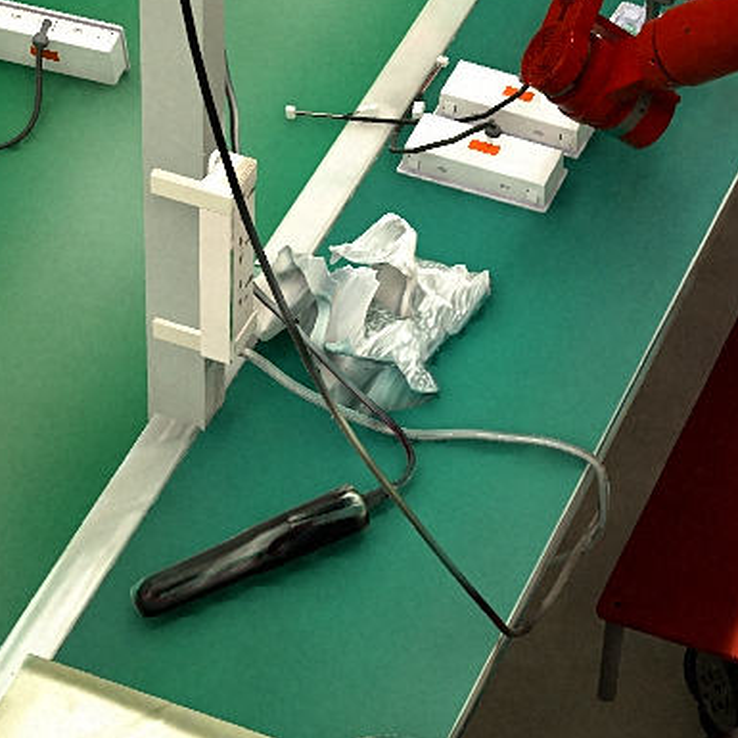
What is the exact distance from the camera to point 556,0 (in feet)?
8.921

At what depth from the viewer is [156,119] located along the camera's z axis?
2.454m

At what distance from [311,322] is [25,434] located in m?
0.254

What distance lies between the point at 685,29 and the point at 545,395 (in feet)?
1.065

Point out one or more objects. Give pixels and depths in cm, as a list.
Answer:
- white housing (535, 163): 286.7 cm
- white power strip (230, 311): 254.9 cm

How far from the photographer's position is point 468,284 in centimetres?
275.1

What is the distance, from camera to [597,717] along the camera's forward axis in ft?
11.384

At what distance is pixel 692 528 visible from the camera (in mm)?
3298

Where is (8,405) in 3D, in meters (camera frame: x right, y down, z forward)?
(-0.292, 0.029, 2.682)

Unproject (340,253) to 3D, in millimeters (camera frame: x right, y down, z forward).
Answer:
(-24, -95, 2718)

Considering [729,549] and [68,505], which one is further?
[729,549]

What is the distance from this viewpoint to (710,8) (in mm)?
2575

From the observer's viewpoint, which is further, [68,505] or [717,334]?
[717,334]

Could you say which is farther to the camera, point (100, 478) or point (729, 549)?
point (729, 549)

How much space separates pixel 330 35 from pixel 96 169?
28.3 cm

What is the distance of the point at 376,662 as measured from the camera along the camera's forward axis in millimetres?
2486

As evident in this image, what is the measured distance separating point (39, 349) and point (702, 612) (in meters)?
0.810

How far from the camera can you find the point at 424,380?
2690 mm
